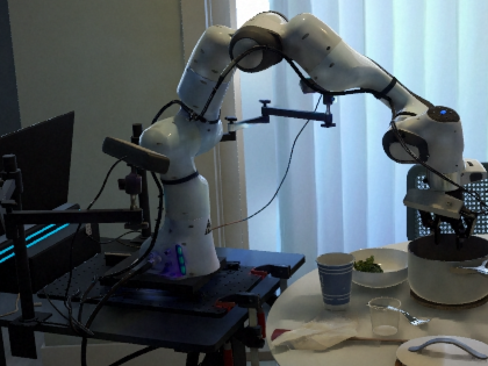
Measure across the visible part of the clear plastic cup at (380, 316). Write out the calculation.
Physical size ≈ 6.0 cm
Edge pixels: (370, 316), (399, 316)
Size in pixels = 399 − 370 = 29 px
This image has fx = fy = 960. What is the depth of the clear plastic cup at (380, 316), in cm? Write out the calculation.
Depth = focal length × physical size / size in pixels = 960 × 6.0 / 29 = 198.6 cm
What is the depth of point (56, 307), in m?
2.321
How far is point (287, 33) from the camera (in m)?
2.085
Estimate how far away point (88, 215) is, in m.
1.669
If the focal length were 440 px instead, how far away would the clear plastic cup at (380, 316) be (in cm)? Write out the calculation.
Depth = focal length × physical size / size in pixels = 440 × 6.0 / 29 = 91.0 cm
